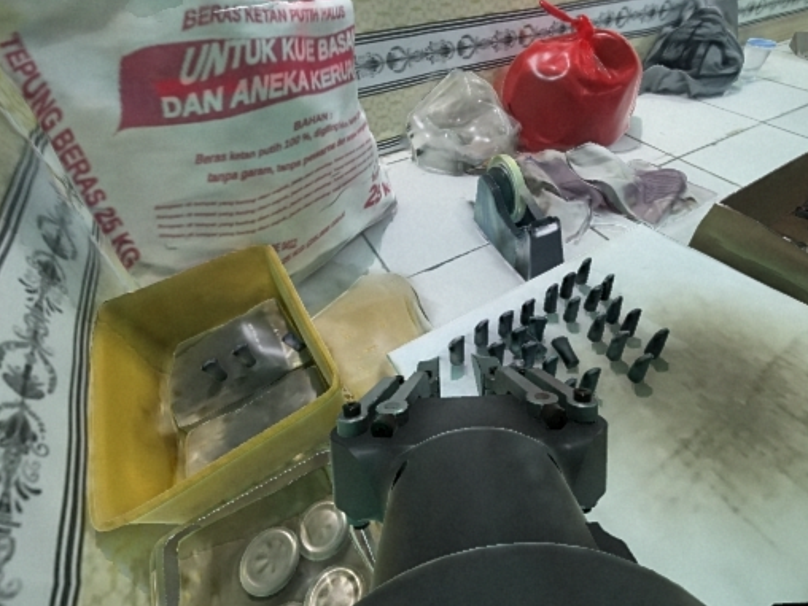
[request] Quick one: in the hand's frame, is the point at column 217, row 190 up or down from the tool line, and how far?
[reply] The TCP, moving up or down in the tool frame to center on the point at column 217, row 190, needs to go 12.8 cm up.
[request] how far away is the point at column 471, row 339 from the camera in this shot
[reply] The camera is 27.4 cm from the point at column 471, row 339.
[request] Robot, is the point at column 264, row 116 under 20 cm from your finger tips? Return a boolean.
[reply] false
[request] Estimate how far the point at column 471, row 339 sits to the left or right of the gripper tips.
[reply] It comes to 1.4 cm to the right.
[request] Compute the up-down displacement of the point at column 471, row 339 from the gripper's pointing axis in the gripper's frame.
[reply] Looks like 0.3 cm up.
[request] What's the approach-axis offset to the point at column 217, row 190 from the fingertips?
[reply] About 12.7 cm, forward only.
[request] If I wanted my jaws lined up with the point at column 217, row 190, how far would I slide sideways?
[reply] Roughly 22.0 cm to the left.
